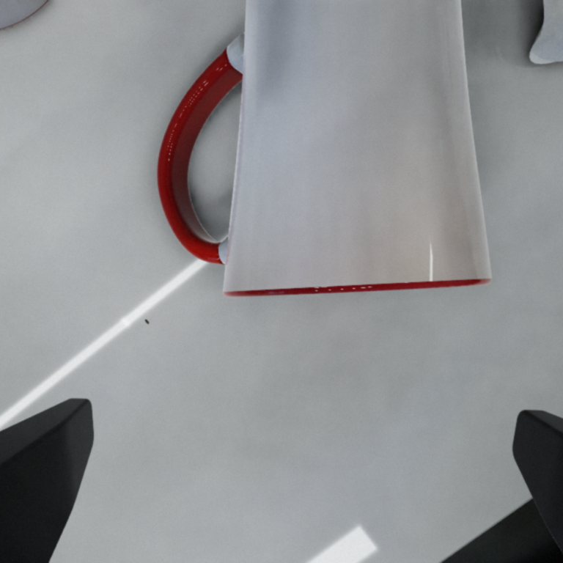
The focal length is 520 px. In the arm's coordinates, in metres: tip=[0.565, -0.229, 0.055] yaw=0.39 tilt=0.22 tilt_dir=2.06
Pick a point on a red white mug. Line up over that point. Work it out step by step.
Red white mug: pixel (352, 127)
Spot straight below the gripper: (280, 337)
Gap right in the image ≈ 0.017 m
Gap up in the image ≈ 0.072 m
Image right, in the arm's axes = (cos(yaw), sin(yaw)) = (cos(0.39), sin(0.39)) = (0.925, 0.380)
Image up, in the arm's axes = (-sin(yaw), cos(yaw)) = (-0.380, 0.925)
Move = gap right × image right + gap up × image up = 0.017 × (0.925, 0.380) + 0.072 × (-0.380, 0.925) = (-0.012, 0.073) m
Target = tip + move = (0.565, -0.229) + (-0.012, 0.073) = (0.553, -0.156) m
Length of the move = √((-0.012)² + 0.073²) = 0.074 m
Lined up to begin with (within 0.02 m)? 0.074 ≥ 0.02, so no
